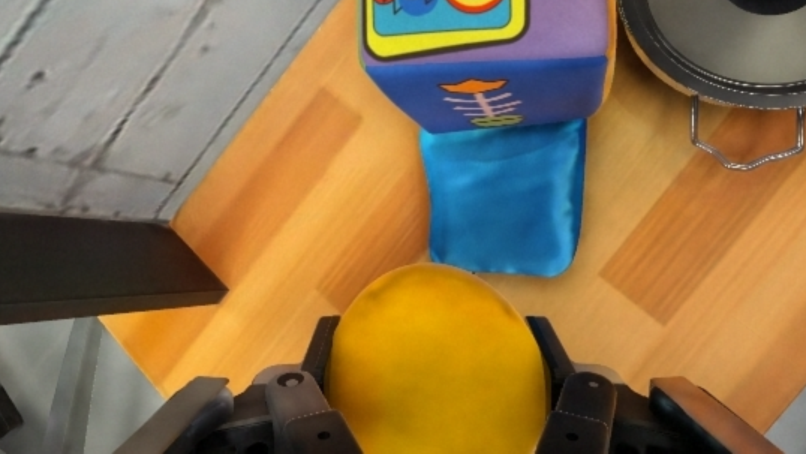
Need to know: does aligning with the cube toy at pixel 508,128 require a leftward move of the jaws?
=> nope
Relative move from jaws to the small silver pot at pixel 800,137?
=> 4.9 in to the right, 2.6 in up, 0.5 in forward
Tool tip moves 4 in along its heading. Still short of the cube toy afterwards?
=> nope
Relative to the claw's center line in the wrist camera, how far up or down is the cube toy?
=> 2.6 in up
